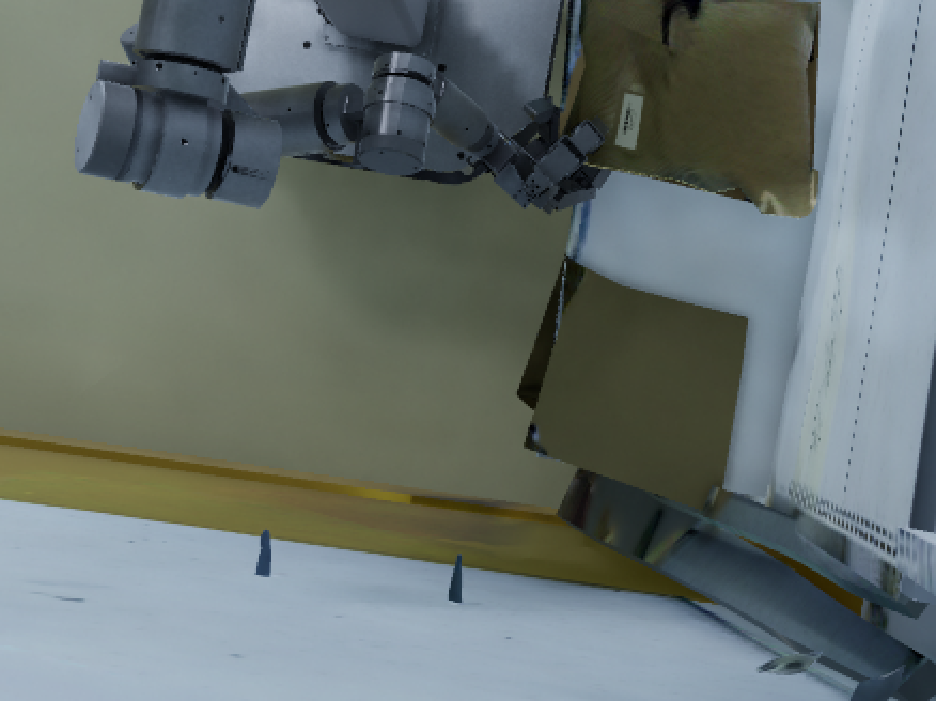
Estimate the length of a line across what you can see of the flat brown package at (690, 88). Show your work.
Physical size ~ 25.5 cm
Edges: (583, 68), (809, 112)
Size in the image = sqrt((809 - 583)**2 + (112 - 68)**2) = 230 px
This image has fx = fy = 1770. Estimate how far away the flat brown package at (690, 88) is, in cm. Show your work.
Distance from the camera = focal length * physical size / size in the image = 1770 * 25.5 / 230 = 196.2 cm
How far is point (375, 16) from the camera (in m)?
2.60
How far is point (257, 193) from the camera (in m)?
1.60
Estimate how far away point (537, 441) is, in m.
2.08
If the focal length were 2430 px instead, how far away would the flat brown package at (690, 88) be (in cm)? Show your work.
Distance from the camera = focal length * physical size / size in the image = 2430 * 25.5 / 230 = 269.4 cm
